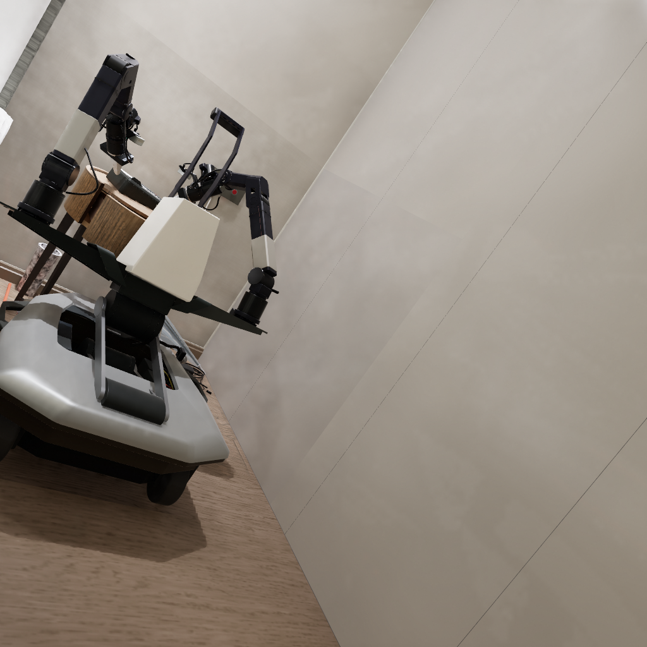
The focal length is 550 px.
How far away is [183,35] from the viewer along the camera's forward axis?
78.75 inches

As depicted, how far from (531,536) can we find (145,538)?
2.915ft

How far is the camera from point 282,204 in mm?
2459

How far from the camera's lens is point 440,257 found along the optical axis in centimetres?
171.4

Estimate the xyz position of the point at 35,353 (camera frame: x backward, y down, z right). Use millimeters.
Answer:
(-1241, 67, -647)

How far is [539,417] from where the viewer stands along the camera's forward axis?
1.276m

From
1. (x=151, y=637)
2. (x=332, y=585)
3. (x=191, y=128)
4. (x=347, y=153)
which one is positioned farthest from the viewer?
(x=347, y=153)

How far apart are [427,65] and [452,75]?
0.625 feet

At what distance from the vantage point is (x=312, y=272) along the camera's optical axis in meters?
2.202

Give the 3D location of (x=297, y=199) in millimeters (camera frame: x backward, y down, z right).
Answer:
(-2480, -555, -118)

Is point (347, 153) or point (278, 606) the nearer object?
point (278, 606)

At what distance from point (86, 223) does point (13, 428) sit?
79.3cm

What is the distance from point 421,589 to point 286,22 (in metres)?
2.008

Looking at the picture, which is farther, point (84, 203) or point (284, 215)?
point (284, 215)

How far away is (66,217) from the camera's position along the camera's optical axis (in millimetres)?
1895

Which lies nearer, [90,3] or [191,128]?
[90,3]

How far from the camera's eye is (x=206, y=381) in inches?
96.27

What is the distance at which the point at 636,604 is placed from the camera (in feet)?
3.289

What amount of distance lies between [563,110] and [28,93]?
1.730 m

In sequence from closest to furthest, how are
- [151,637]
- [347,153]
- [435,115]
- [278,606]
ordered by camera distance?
[151,637] < [278,606] < [435,115] < [347,153]

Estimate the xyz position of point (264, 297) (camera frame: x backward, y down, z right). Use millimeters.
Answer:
(-1763, -82, -189)

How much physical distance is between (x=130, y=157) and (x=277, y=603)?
4.493 ft

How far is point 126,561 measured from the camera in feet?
4.030
